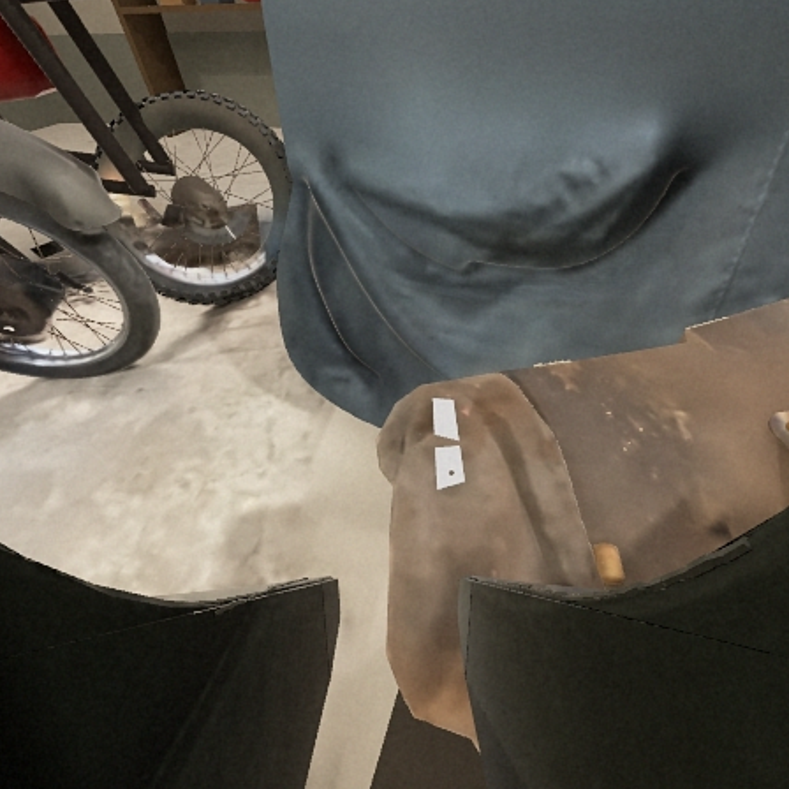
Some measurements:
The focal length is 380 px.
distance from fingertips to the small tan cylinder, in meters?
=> 0.170 m
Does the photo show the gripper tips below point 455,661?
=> no
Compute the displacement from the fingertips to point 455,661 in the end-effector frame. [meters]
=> 0.024 m right, 0.111 m down, 0.064 m forward
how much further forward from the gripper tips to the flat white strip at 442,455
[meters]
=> 0.150 m
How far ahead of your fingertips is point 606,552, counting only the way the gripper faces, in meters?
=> 0.101 m
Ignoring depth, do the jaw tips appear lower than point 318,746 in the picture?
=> no
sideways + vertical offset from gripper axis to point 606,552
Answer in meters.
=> 0.110 m right, 0.082 m down
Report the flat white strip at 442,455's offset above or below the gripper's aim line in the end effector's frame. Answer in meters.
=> 0.049 m down
